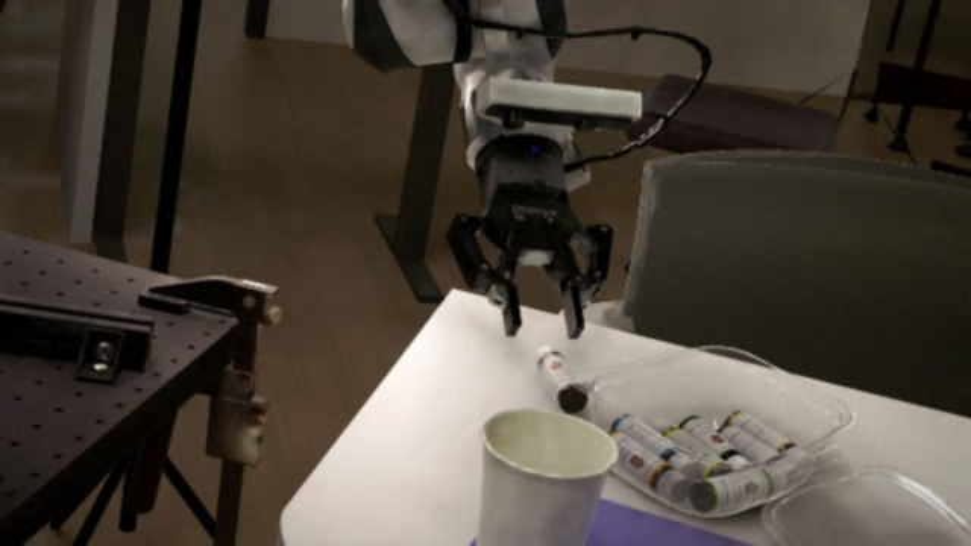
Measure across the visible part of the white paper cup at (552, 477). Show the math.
Physical span: about 7.7 cm
Edges: (481, 476), (606, 479)
Span in the image = sqrt((606 - 481)^2 + (479 - 476)^2) = 125 px
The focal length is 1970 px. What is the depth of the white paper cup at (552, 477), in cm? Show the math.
Depth = focal length * physical span / span in the image = 1970 * 7.7 / 125 = 121.4 cm
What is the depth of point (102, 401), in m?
1.325
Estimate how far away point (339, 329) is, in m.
3.477
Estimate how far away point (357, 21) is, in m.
1.617
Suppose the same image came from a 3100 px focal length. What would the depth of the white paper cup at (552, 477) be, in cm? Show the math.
Depth = focal length * physical span / span in the image = 3100 * 7.7 / 125 = 191.0 cm
